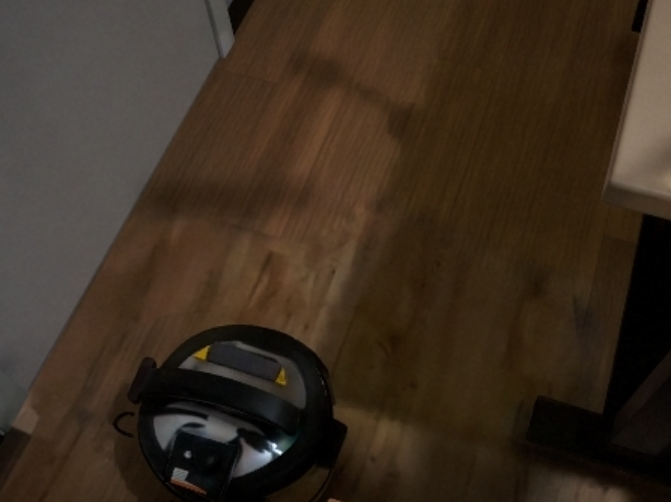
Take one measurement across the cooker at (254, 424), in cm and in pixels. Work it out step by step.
Actual span ≈ 27.4 cm
Endpoints: (146, 461), (335, 398)
Span in pixels = √((335 − 146)² + (461 − 398)²) = 199 px
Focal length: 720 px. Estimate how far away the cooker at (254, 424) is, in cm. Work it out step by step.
Distance from the camera = focal length × actual span / span in pixels = 720 × 27.4 / 199 = 99.1 cm
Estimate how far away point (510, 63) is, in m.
1.617
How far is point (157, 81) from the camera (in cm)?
138.0
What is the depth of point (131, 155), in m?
1.366
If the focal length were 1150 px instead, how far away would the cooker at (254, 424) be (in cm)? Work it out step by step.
Distance from the camera = focal length × actual span / span in pixels = 1150 × 27.4 / 199 = 158.3 cm
